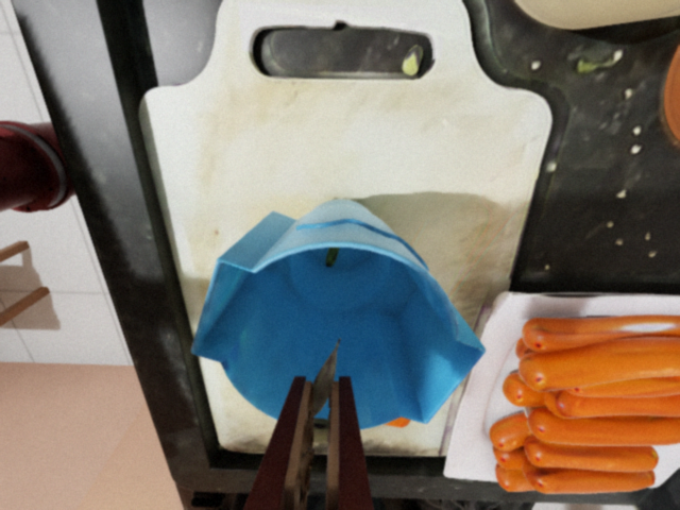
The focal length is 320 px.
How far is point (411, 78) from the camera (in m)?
0.191
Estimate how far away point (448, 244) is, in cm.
23.1
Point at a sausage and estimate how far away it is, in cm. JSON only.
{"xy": [565, 336], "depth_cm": 23.1}
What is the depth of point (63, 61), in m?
0.172
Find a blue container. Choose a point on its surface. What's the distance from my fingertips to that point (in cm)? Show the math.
Where the fingertips would meet: pixel (322, 412), depth: about 10.1 cm
Blue container: pixel (407, 351), depth: about 17.5 cm
Ahead = object depth - fingertip depth = 17.5 - 10.1 = 7.4 cm
Right of the fingertips: about 4.2 cm
Down from the fingertips: about 0.3 cm
Total distance = sqrt(ahead^2 + right^2 + down^2) = sqrt(7.4^2 + 4.2^2 + 0.3^2) = 8.5 cm
